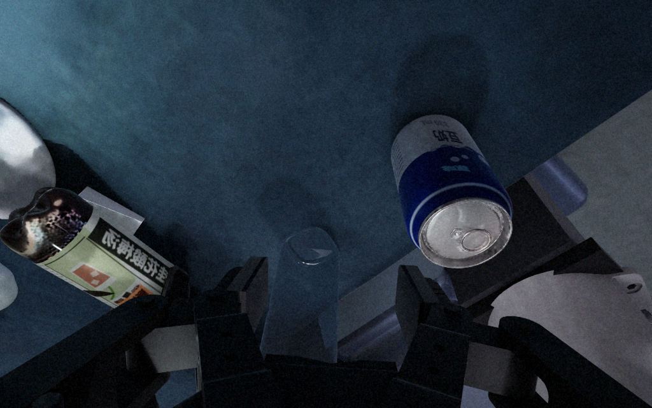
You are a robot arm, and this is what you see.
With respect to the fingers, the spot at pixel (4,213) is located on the left.
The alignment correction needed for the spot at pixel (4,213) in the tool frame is 32.4 centimeters to the left and 1.6 centimeters down.
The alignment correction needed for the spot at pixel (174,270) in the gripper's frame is 16.4 centimeters to the left and 7.7 centimeters down.
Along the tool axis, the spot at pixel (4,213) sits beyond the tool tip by 19.7 centimeters.
